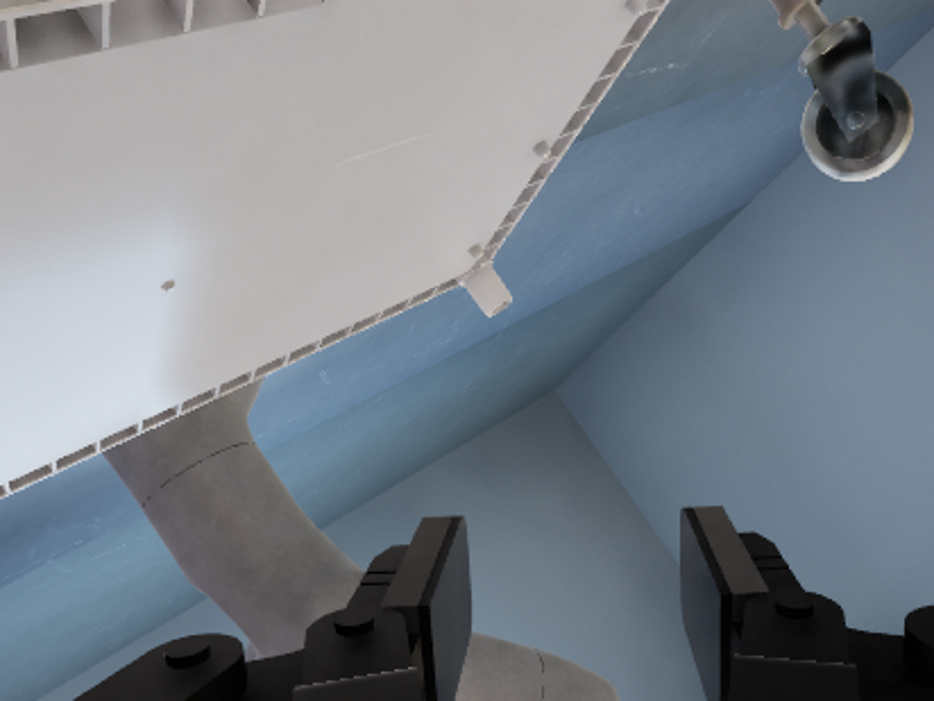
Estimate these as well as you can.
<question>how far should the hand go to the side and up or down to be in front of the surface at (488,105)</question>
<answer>left 3.3 centimeters, then up 9.6 centimeters</answer>
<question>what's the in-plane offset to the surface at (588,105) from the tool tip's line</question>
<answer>right 1.0 centimeters, then up 10.2 centimeters</answer>
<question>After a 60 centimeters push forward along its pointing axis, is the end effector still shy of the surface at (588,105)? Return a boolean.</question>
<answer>false</answer>
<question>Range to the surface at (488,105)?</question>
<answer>37.1 centimeters</answer>
